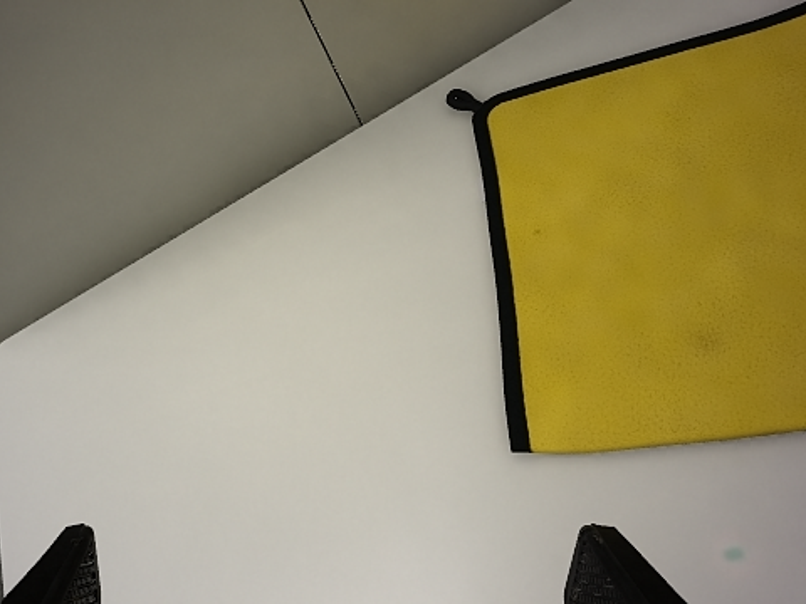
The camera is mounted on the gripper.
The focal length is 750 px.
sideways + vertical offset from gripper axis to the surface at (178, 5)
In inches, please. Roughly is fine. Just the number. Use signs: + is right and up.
-4, 2
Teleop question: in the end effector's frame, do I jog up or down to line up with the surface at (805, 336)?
down
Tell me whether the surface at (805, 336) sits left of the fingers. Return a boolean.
false
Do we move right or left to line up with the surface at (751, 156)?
right
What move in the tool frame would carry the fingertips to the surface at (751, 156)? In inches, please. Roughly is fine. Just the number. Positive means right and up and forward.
10, -1, 14
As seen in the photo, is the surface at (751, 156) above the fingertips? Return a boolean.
true
